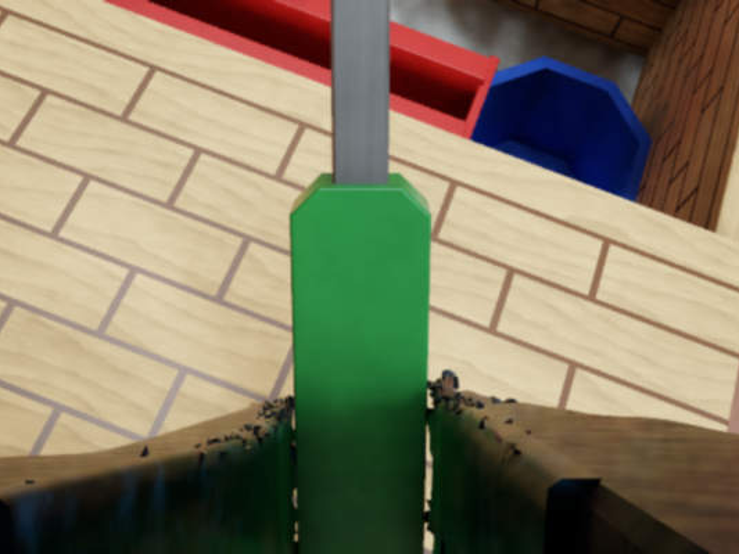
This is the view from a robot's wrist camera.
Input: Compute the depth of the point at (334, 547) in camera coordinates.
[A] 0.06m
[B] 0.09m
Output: [B] 0.09m
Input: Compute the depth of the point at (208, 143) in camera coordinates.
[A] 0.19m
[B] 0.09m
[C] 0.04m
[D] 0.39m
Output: [A] 0.19m
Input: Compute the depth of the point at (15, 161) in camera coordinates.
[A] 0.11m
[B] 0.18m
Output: [B] 0.18m
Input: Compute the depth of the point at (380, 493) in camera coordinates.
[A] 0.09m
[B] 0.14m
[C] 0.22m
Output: [A] 0.09m
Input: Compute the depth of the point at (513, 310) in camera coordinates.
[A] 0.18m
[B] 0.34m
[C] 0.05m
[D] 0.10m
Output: [A] 0.18m
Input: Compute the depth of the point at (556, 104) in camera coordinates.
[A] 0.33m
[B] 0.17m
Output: [A] 0.33m
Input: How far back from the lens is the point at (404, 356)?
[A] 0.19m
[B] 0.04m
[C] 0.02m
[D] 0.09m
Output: [D] 0.09m
